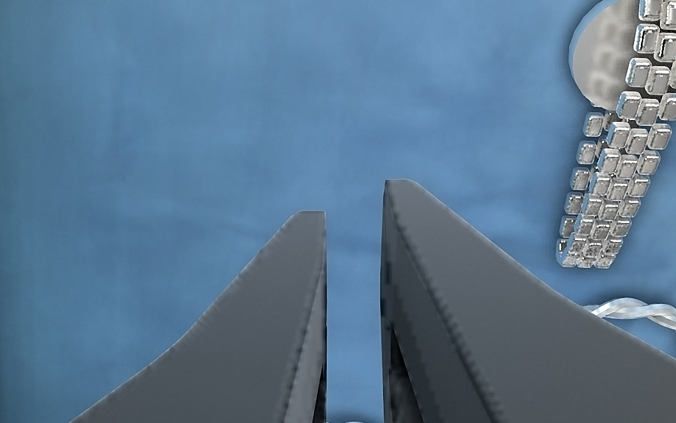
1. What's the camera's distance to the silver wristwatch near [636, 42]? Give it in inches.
4.8 in
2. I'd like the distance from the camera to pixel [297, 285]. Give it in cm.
5.5 cm
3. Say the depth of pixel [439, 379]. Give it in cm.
4.3 cm
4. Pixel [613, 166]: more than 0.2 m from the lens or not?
No
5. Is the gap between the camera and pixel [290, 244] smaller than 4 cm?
No
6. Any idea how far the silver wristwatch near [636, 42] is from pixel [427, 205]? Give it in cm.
7.2 cm
